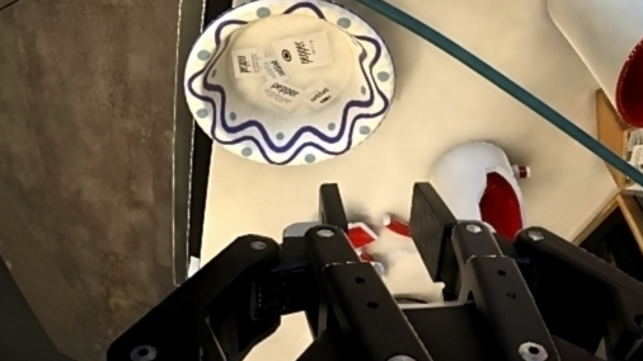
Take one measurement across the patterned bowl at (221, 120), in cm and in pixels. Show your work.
True size ≈ 14.6 cm
Edge pixels: (184, 79), (395, 79)
Size in the image = 395 - 184 = 211 px
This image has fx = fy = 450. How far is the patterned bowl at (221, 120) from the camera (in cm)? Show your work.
Depth = focal length * true size / size in the image = 450 * 14.6 / 211 = 31.1 cm
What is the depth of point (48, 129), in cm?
151.8
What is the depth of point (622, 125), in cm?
31.0
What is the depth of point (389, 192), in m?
0.449
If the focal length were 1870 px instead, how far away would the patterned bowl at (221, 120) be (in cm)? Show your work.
Depth = focal length * true size / size in the image = 1870 * 14.6 / 211 = 129.4 cm
